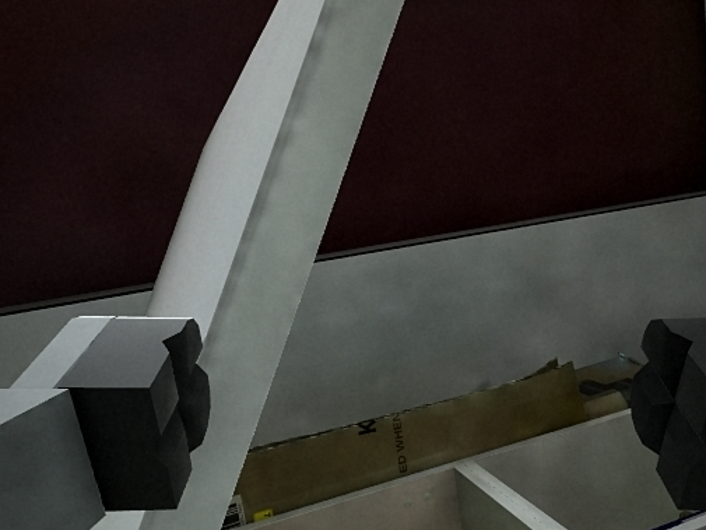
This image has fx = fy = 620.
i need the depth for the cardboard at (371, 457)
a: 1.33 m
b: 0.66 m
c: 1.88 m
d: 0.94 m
d
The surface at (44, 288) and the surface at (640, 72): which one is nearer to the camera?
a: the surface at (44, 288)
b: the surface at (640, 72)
a
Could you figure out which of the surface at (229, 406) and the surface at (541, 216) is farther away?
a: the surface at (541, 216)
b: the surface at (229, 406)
a
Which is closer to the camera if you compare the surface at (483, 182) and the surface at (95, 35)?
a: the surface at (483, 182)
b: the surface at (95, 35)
b
